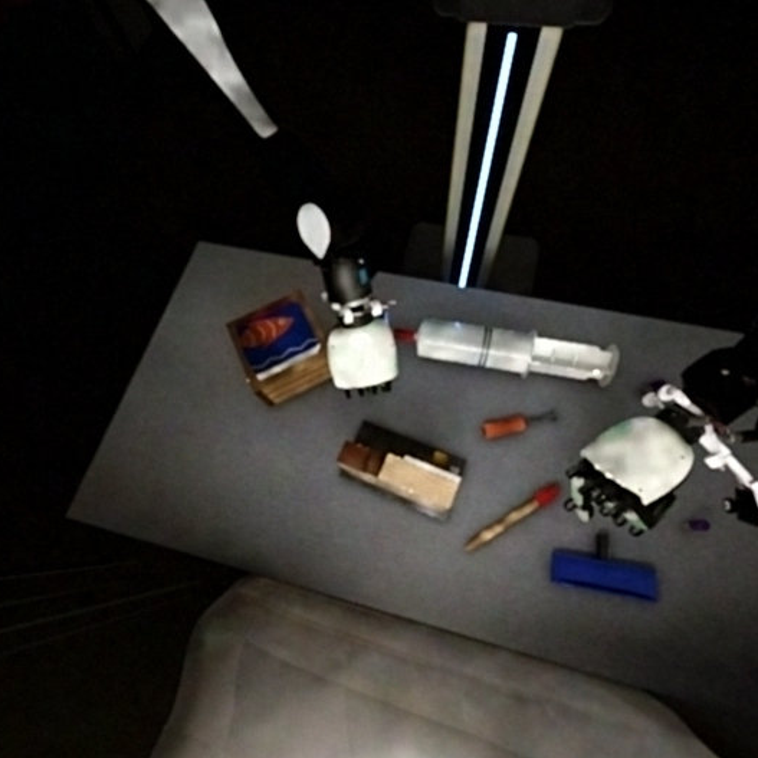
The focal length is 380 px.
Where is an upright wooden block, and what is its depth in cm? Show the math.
Pixel: (384, 460)
Endpoints: (343, 445), (455, 490)
Size in pixels = sqrt((455 - 343)^2 + (490 - 445)^2) = 121 px
True size ≈ 16.5 cm
Depth = focal length * true size / size in pixels = 380 * 16.5 / 121 = 51.8 cm
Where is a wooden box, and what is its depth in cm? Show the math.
Pixel: (261, 337)
Endpoints: (244, 354), (309, 323)
Size in pixels = sqrt((309 - 244)^2 + (354 - 323)^2) = 72 px
True size ≈ 12.4 cm
Depth = focal length * true size / size in pixels = 380 * 12.4 / 72 = 65.4 cm
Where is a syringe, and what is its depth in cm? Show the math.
Pixel: (534, 348)
Endpoints: (414, 338), (618, 364)
Size in pixels = sqrt((618 - 414)^2 + (364 - 338)^2) = 206 px
True size ≈ 34.1 cm
Depth = focal length * true size / size in pixels = 380 * 34.1 / 206 = 62.9 cm
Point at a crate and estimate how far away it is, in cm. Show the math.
Pixel: (284, 384)
Endpoints: (261, 308), (301, 391)
Size in pixels = sqrt((301 - 261)^2 + (391 - 308)^2) = 92 px
True size ≈ 16.8 cm
Depth = focal length * true size / size in pixels = 380 * 16.8 / 92 = 69.4 cm
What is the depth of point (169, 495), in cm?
67.5
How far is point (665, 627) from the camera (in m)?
0.56
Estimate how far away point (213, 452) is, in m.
0.69
